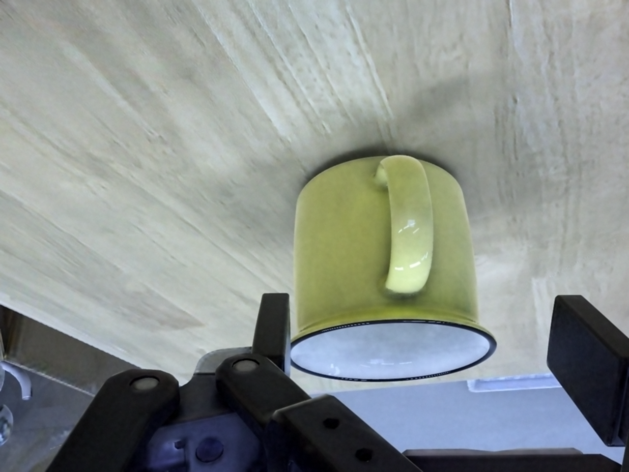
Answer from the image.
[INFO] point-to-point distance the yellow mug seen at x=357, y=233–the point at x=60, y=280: 9.7 in
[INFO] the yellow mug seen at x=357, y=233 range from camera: 10.7 in
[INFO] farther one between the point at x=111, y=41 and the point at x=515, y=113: the point at x=515, y=113
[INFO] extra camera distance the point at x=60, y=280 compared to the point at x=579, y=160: 4.9 in
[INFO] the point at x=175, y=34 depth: 8.9 in
